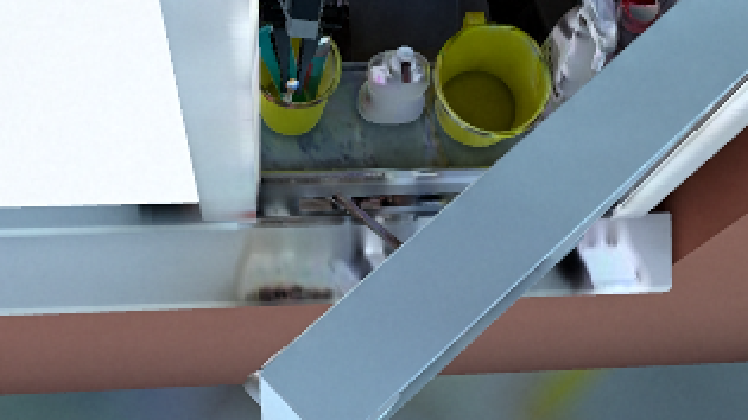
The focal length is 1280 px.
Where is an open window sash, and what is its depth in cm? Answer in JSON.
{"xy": [466, 266], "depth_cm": 81.1}
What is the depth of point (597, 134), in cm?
84.2
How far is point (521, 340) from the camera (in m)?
2.283
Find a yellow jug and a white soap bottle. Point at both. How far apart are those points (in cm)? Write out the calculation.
Yellow jug: pixel (471, 107), depth ≈ 169.4 cm
White soap bottle: pixel (378, 88), depth ≈ 156.1 cm
Gap in the image plane ≈ 11.6 cm
Depth gap = 169.4 - 156.1 = 13.3 cm
Straight-line distance = √(gap in the image plane² + depth gap²) = √(11.6² + 13.3²) = 17.6 cm
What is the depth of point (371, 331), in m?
0.793
